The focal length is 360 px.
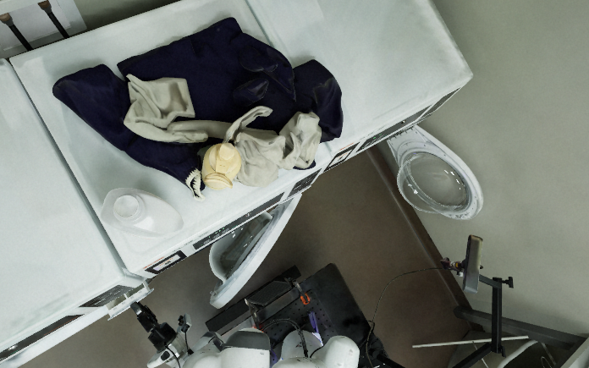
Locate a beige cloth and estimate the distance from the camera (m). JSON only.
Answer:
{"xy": [301, 137], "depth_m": 0.992}

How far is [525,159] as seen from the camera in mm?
1504

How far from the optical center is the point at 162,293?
200.2cm

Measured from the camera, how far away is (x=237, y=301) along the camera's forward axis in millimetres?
2107

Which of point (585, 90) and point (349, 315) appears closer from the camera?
point (585, 90)

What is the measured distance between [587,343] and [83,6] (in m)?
2.425

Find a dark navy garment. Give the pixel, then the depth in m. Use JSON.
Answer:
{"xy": [219, 74], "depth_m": 1.031}

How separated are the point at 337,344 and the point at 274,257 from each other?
119.0 centimetres

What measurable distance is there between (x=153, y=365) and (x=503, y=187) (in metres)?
1.628

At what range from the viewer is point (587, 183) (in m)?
1.339

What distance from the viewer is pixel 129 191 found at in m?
0.760

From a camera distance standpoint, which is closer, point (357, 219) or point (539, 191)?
point (539, 191)

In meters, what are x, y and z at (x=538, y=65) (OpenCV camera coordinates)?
(0.873, -0.424, 1.271)

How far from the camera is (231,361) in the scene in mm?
827

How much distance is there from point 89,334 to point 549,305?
2.377 m

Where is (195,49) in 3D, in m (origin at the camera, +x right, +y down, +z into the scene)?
(-0.292, -0.395, 1.045)

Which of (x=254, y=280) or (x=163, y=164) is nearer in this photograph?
(x=163, y=164)

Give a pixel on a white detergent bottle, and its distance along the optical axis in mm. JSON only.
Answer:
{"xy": [165, 216], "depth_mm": 782}

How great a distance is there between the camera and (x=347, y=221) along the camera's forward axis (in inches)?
93.63

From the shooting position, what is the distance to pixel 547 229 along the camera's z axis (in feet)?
5.233

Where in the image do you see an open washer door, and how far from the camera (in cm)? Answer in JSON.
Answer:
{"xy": [422, 183], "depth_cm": 185.3}
